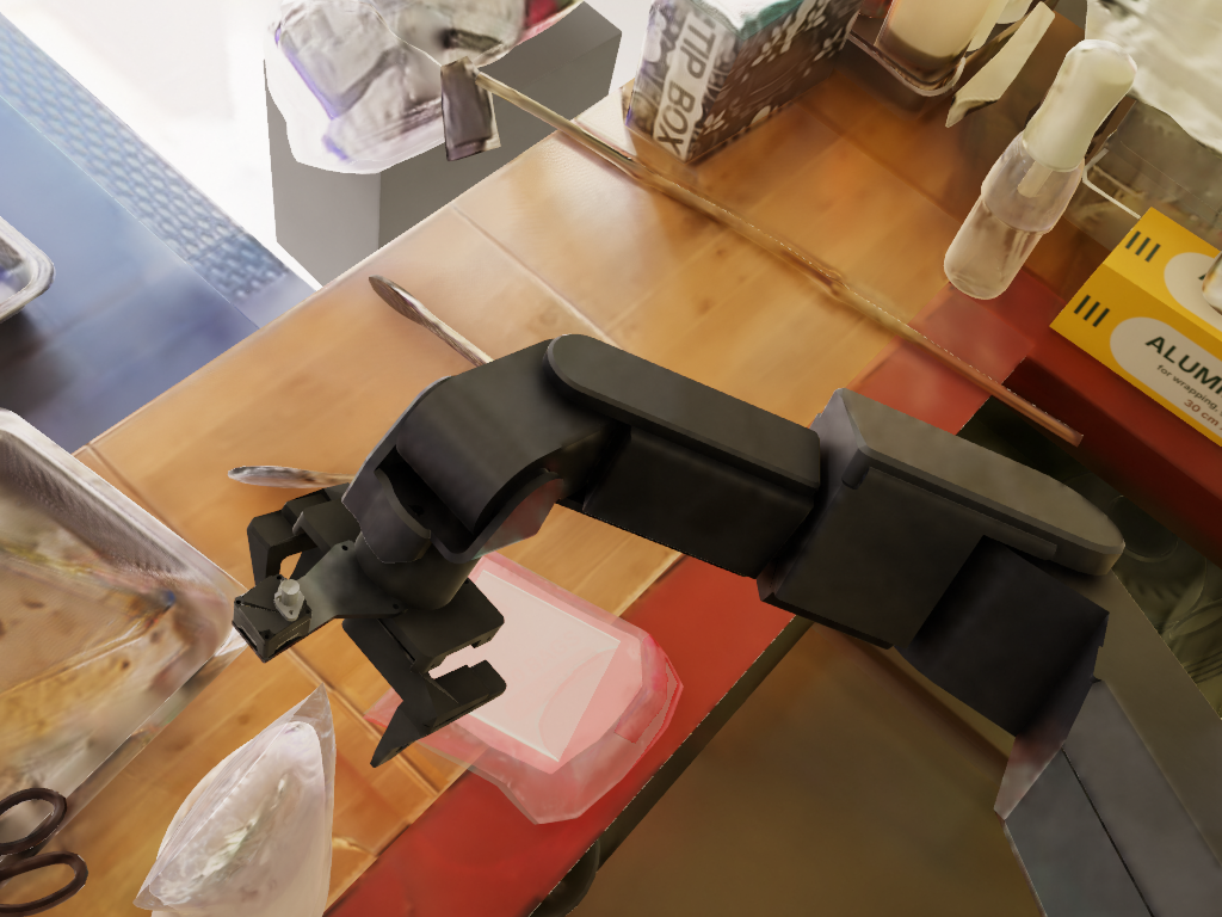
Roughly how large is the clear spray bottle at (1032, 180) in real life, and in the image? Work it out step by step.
Real size ≈ 27.8 cm
Edges: (960, 291), (1121, 47)
Apparent size = √((1121 − 960)² + (291 − 47)²) = 292 px
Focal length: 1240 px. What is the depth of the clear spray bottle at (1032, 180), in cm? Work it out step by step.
Distance from the camera = focal length × real size ÷ apparent size = 1240 × 27.8 ÷ 292 = 118.1 cm
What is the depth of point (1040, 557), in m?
0.618
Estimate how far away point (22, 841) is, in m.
0.773
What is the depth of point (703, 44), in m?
1.161
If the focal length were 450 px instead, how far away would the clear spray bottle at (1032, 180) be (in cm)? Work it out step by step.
Distance from the camera = focal length × real size ÷ apparent size = 450 × 27.8 ÷ 292 = 42.8 cm
